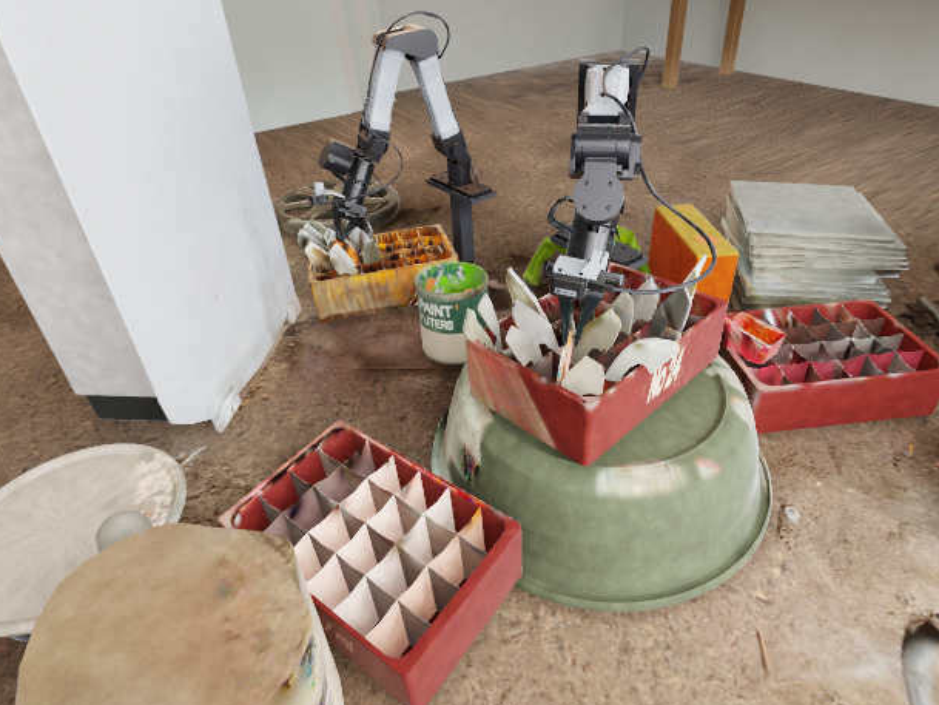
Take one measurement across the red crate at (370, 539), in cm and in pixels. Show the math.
Actual size ≈ 38.6 cm
Edges: (286, 462), (480, 632)
Size in the image = √((480 - 286)² + (632 - 462)²) = 258 px
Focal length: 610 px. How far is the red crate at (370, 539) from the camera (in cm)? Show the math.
Distance = focal length × actual size / size in the image = 610 × 38.6 / 258 = 91.3 cm
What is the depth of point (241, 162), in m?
1.257
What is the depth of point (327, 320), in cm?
150.6
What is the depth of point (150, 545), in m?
0.666
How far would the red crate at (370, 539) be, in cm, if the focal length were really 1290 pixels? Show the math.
Distance = focal length × actual size / size in the image = 1290 × 38.6 / 258 = 193.0 cm
